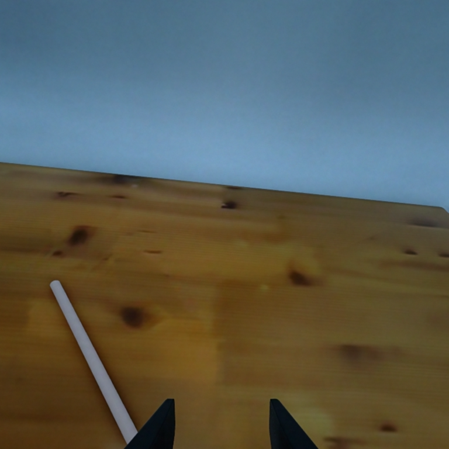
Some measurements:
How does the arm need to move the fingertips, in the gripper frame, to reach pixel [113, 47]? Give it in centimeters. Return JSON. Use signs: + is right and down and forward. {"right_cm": -11.6, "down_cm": -22.8, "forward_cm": 20.8}
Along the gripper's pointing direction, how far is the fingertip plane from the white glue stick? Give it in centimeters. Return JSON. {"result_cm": 6.9}
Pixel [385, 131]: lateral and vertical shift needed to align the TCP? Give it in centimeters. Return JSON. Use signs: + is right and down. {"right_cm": 20.3, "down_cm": -15.2}
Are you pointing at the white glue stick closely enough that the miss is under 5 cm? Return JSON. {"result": false}
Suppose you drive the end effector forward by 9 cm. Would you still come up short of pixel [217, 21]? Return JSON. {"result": true}
